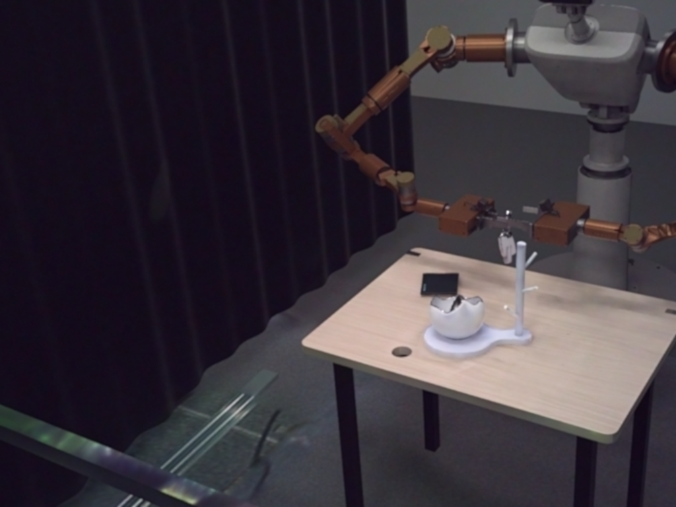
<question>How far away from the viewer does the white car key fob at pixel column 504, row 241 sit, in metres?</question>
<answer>2.38 meters or so.</answer>
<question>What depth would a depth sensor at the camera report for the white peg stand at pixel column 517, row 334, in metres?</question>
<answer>Roughly 2.24 meters.</answer>
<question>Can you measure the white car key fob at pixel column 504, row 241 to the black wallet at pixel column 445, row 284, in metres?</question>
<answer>Roughly 0.21 meters.</answer>
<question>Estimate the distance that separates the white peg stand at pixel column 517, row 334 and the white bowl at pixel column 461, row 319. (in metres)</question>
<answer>It comes to 0.15 meters.</answer>
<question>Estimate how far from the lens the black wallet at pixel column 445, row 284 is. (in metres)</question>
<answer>Depth: 2.49 meters.</answer>
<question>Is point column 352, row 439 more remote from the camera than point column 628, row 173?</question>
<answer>No.</answer>
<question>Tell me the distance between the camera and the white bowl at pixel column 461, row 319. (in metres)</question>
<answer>Its depth is about 2.19 meters.</answer>
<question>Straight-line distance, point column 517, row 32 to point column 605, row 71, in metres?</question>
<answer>Roughly 0.31 meters in a straight line.</answer>
